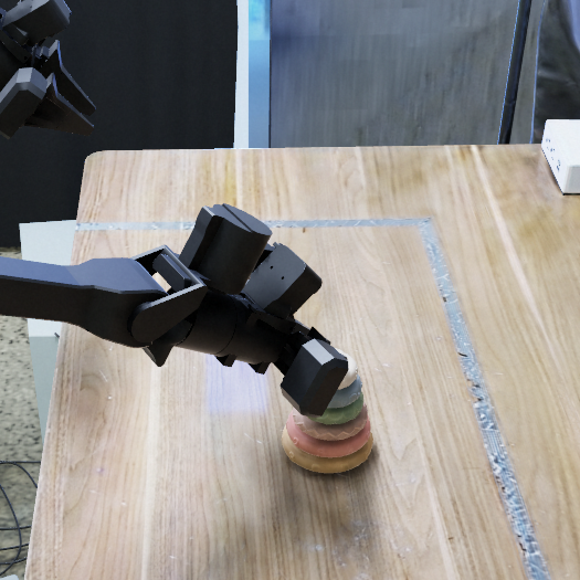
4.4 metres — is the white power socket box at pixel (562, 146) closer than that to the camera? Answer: yes
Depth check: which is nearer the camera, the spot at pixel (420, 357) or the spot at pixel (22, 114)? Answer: The spot at pixel (22, 114) is closest.
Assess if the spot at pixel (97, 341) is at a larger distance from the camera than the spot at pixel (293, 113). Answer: no
